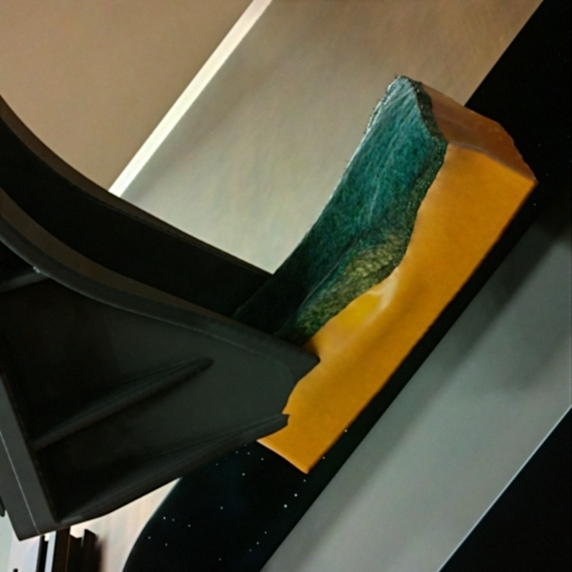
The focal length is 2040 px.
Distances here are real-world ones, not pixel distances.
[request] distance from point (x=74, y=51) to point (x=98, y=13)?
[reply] 2.6 centimetres
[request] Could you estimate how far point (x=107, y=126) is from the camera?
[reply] 114.3 centimetres
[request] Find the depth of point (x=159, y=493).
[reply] 80.0 centimetres
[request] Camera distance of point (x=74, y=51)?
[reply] 112.5 centimetres
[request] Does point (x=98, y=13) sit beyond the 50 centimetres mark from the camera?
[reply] yes
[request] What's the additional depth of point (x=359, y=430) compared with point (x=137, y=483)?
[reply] 14.3 centimetres
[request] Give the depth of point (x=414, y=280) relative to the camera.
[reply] 49.2 centimetres
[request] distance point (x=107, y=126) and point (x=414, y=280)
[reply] 67.0 centimetres
